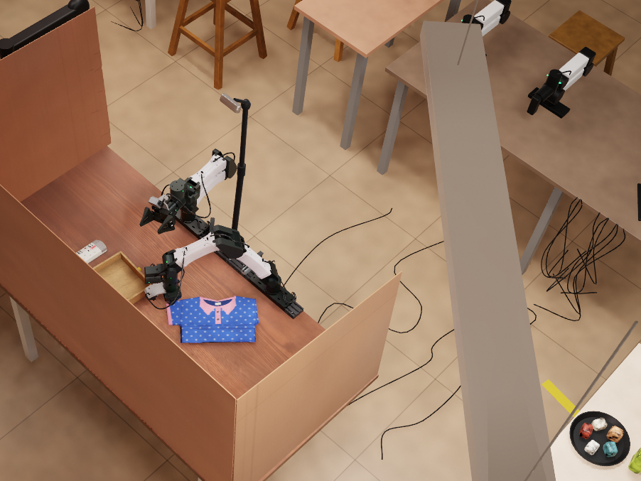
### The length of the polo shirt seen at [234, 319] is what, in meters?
0.36 m

